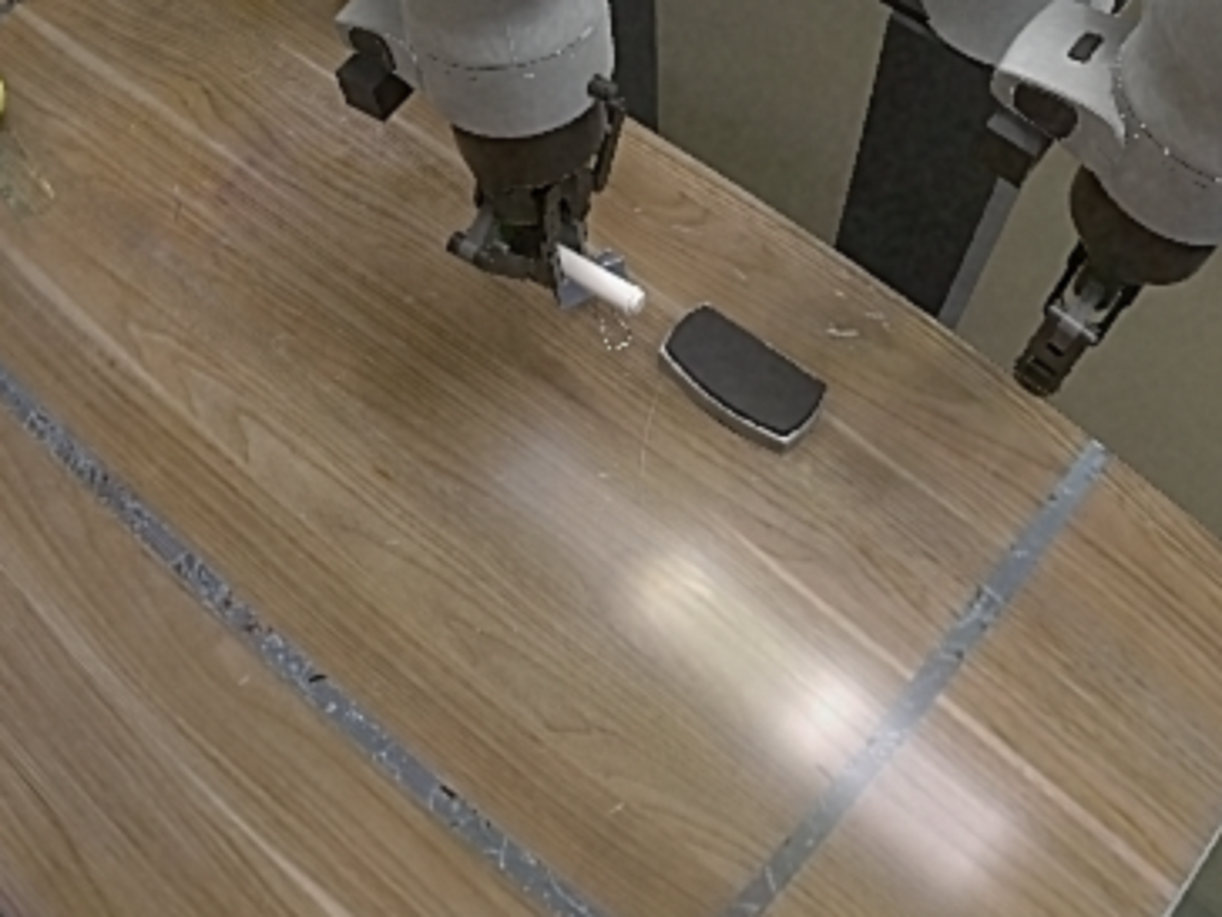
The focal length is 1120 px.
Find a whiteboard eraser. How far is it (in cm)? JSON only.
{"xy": [783, 418], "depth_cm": 70.3}
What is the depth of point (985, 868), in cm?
62.9
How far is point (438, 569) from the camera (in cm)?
71.8
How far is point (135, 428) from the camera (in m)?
0.771
